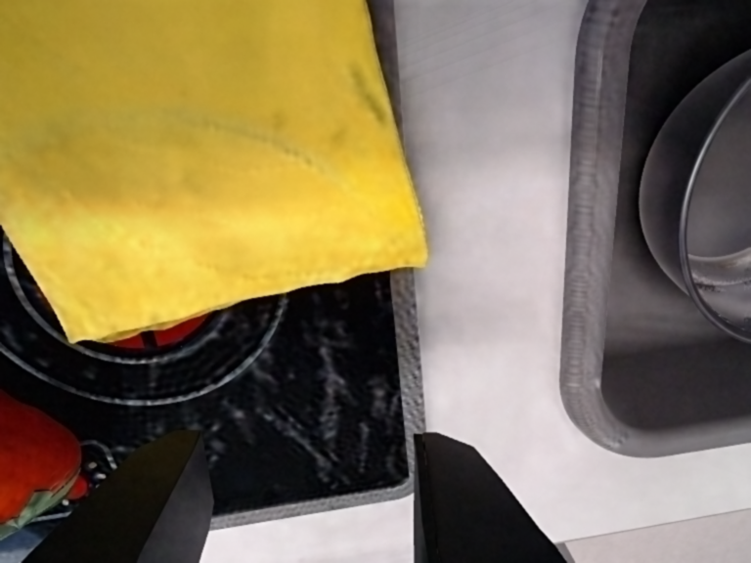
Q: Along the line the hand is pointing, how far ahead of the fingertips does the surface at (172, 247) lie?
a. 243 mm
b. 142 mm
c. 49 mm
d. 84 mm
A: c
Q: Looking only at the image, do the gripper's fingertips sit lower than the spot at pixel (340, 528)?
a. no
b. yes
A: a
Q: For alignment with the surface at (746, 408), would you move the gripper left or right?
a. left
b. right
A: b
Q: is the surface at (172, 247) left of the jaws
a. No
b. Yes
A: b
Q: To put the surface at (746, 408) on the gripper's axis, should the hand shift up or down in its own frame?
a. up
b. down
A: b
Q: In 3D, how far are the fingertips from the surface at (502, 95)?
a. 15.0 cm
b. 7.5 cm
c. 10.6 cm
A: c
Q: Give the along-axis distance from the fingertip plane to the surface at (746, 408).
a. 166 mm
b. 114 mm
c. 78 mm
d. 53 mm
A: c
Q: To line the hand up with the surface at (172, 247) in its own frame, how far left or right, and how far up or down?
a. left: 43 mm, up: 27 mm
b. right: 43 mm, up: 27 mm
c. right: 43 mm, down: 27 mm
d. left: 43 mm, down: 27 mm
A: a
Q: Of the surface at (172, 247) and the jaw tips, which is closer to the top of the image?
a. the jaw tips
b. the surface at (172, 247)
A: b
